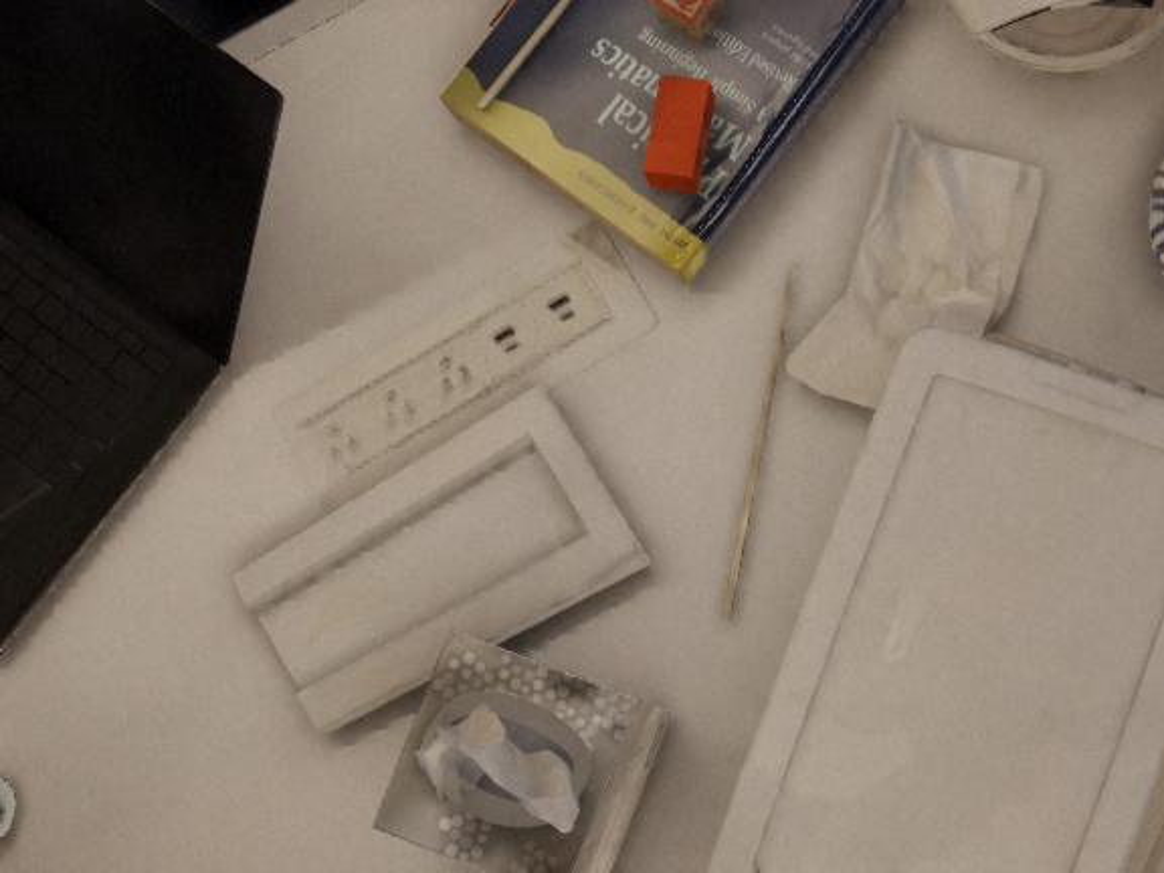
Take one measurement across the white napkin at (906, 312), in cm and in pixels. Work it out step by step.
Real span ~ 17.3 cm
Edges: (864, 405), (980, 151)
Span in pixels = sqrt((980 - 864)**2 + (405 - 151)**2) = 279 px
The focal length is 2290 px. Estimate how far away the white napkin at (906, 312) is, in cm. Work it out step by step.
Depth = focal length * real span / span in pixels = 2290 * 17.3 / 279 = 142.0 cm
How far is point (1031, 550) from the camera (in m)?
1.209
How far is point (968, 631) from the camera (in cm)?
120.6
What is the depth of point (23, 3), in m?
1.299
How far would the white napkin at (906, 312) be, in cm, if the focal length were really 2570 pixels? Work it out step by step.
Depth = focal length * real span / span in pixels = 2570 * 17.3 / 279 = 159.4 cm
